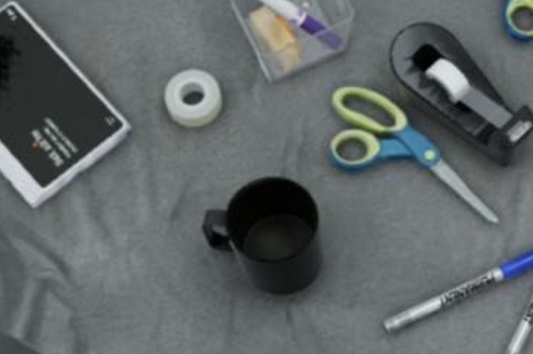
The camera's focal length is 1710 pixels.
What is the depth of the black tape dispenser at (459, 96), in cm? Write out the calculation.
Physical size: about 16.4 cm
Edge pixels: (395, 35), (519, 154)
Size in pixels = sqrt((519 - 395)^2 + (154 - 35)^2) = 172 px
Depth = focal length * physical size / size in pixels = 1710 * 16.4 / 172 = 163.0 cm
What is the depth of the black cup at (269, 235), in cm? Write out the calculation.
Physical size: about 9.4 cm
Edge pixels: (240, 267), (310, 193)
Size in pixels = sqrt((310 - 240)^2 + (267 - 193)^2) = 102 px
Depth = focal length * physical size / size in pixels = 1710 * 9.4 / 102 = 157.6 cm
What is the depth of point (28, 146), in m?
1.660
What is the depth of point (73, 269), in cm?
162.7
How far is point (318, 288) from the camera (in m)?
1.605
